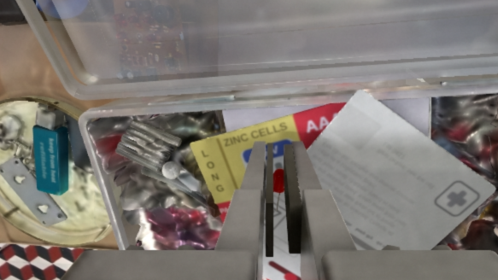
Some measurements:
In this image, is the teal lighter at (48, 118) less than 10 cm from the tips of the fingers?
A: Yes B: No
Answer: B
Robot: what's my move to the grey metal plate at (27, 197) in my own frame, on all axes?
A: 23.2 cm right, 11.2 cm down, 15.8 cm forward B: 23.2 cm right, 11.2 cm up, 15.8 cm forward C: 23.2 cm left, 11.2 cm up, 15.8 cm forward D: 23.2 cm left, 11.2 cm down, 15.8 cm forward
Answer: D
